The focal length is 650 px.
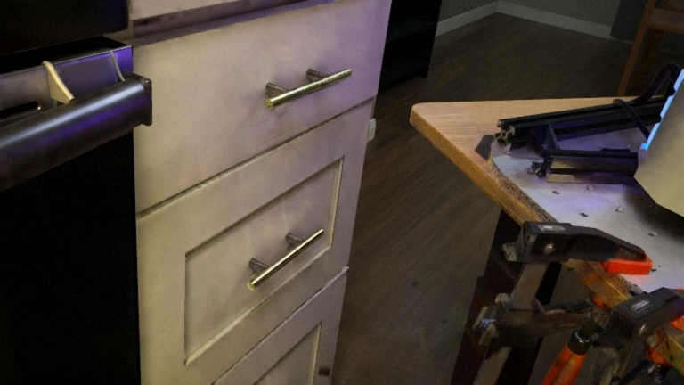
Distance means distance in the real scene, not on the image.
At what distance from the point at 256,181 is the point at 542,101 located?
39.7 cm

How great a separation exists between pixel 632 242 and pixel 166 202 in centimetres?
41.0

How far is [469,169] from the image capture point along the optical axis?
2.197ft

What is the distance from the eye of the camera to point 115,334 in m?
0.58

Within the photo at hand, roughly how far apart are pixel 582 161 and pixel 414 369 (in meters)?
0.95

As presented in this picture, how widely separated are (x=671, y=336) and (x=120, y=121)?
40.4 cm

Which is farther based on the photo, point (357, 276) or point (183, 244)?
point (357, 276)

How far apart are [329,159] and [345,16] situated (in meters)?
0.19

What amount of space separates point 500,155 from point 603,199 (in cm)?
10.9

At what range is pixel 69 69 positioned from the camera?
43.9 centimetres

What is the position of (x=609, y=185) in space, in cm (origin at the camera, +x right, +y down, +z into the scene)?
(25.5, -0.6, 62.3)

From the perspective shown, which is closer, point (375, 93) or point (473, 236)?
point (375, 93)

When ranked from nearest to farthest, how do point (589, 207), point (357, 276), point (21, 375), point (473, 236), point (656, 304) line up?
1. point (656, 304)
2. point (21, 375)
3. point (589, 207)
4. point (357, 276)
5. point (473, 236)

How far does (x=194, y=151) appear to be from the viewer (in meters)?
0.62

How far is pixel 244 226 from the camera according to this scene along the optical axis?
0.75 metres

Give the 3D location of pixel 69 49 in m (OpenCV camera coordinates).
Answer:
(-0.190, -0.100, 0.456)

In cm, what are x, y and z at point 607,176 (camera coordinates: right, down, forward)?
(25.3, -1.6, 62.1)

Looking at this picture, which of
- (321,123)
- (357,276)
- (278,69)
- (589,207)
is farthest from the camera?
(357,276)

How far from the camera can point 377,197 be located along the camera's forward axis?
7.030 feet

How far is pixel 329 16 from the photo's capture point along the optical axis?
742 mm

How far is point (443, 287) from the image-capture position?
1.74 m

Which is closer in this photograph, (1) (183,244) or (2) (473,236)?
(1) (183,244)

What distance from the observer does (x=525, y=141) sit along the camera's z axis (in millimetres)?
675
